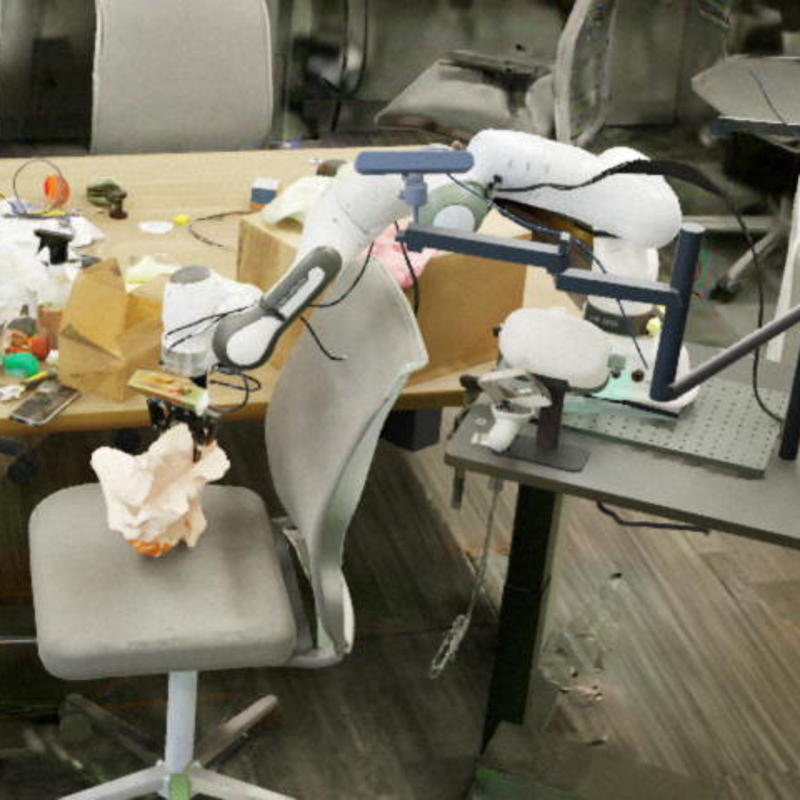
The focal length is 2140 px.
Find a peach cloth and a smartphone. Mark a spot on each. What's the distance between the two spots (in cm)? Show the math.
Peach cloth: at (144, 485), depth ≈ 357.6 cm
Smartphone: at (39, 417), depth ≈ 382.9 cm
Offset across the image ≈ 23.5 cm
Depth offset = 382.9 - 357.6 = 25.3 cm
Total distance = √(offset across the image² + depth offset²) = √(23.5² + 25.3²) = 34.5 cm
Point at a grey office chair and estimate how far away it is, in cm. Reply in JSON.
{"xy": [112, 614], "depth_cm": 356.7}
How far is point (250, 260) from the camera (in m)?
4.054
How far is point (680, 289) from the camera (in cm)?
304.5
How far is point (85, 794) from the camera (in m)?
3.888
